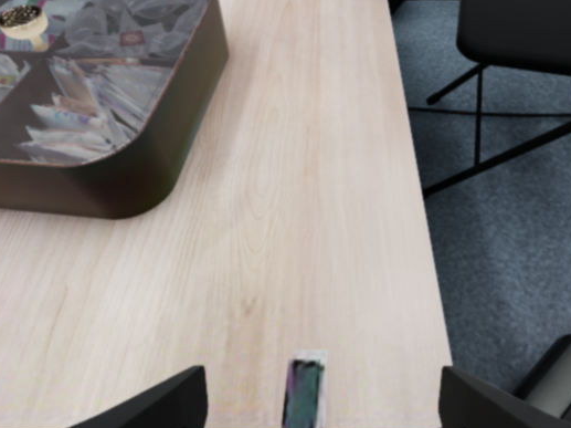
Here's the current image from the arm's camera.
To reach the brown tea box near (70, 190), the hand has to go left.
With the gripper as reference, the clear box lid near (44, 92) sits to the left.
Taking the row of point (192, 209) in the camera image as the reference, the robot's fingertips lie below it.
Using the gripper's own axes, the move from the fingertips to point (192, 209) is 10.2 centimeters left, 0.3 centimeters up and 20.2 centimeters forward.
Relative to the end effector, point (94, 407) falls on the left.
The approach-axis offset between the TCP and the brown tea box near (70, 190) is 16.9 centimeters.
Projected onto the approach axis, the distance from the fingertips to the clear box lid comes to 21.2 centimeters.
